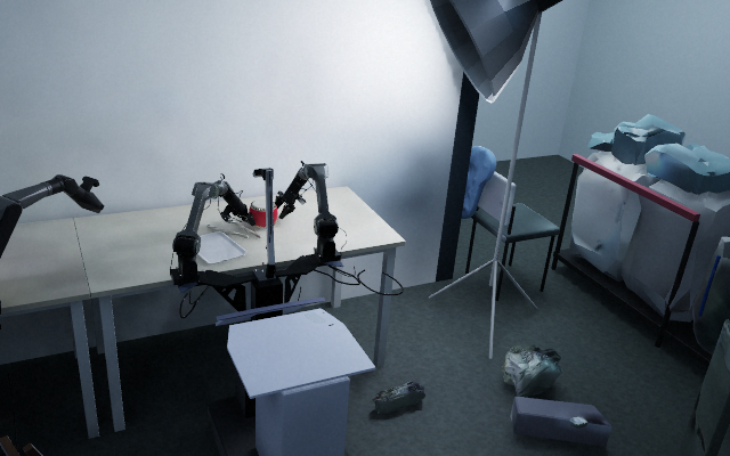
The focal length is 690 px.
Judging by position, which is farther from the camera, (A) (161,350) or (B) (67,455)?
(A) (161,350)

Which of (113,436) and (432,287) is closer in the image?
(113,436)

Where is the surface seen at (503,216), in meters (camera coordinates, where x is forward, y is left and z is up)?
(3.780, -0.759, 0.066)

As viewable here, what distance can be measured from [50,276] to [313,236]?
1.147 meters

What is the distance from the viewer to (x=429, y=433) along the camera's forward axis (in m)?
3.209

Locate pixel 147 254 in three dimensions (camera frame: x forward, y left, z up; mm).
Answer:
(3014, 950, -117)

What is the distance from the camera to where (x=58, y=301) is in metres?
2.665

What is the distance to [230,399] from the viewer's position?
3124 mm

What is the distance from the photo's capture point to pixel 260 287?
2820 millimetres

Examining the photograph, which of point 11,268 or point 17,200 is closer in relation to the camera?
point 17,200

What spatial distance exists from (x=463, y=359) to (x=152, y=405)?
63.76 inches

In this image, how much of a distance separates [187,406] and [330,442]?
979 millimetres

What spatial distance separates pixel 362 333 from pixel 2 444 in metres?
2.189

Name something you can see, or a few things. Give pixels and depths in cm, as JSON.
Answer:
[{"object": "white tray", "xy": [225, 245], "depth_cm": 313.3}]

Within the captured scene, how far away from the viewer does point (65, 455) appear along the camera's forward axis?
293.4 cm

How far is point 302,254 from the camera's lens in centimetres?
311.4

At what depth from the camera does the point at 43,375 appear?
3.383 meters

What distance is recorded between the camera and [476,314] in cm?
416.4
